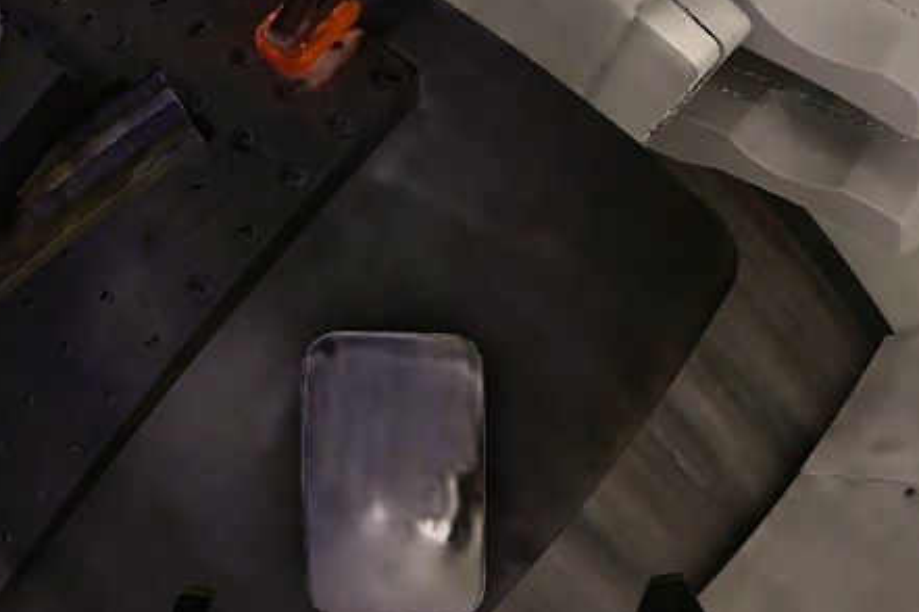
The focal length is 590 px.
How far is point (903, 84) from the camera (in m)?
0.24
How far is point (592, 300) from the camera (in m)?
0.21
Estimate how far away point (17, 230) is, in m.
0.17
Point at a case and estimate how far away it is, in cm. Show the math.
Pixel: (415, 471)
Endpoints: (300, 475), (485, 475)
Apparent span = 485 - 300 = 185 px
True span ≈ 5.8 cm
Depth = focal length * true span / apparent span = 590 * 5.8 / 185 = 18.5 cm
